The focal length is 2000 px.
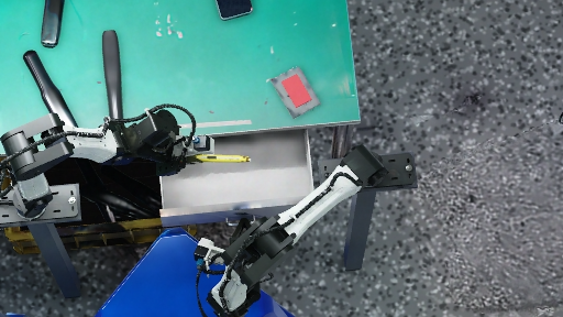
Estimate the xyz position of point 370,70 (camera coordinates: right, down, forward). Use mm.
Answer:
(236, -233, 5344)

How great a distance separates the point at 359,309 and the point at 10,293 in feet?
2.967

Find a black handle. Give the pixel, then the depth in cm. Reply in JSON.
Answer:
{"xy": [37, 70], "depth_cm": 439.9}

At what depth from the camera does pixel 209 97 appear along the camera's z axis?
4.403m

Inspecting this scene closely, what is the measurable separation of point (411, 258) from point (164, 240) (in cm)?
86.2

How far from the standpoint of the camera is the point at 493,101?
17.467 ft

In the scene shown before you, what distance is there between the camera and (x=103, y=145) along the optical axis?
13.329ft

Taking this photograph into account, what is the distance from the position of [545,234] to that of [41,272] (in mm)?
1319

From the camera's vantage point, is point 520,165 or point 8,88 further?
point 520,165

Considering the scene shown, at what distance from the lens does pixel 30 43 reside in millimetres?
4434

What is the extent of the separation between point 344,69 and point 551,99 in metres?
1.074

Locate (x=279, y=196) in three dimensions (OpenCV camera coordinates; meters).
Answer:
(-0.004, 0.086, 4.537)

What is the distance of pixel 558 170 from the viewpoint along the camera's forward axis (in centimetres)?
527.9

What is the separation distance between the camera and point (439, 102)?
17.463ft

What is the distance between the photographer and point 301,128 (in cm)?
440.3

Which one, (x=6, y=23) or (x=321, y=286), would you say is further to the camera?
(x=321, y=286)

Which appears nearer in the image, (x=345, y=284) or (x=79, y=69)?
(x=79, y=69)

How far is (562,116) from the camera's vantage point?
531.0cm
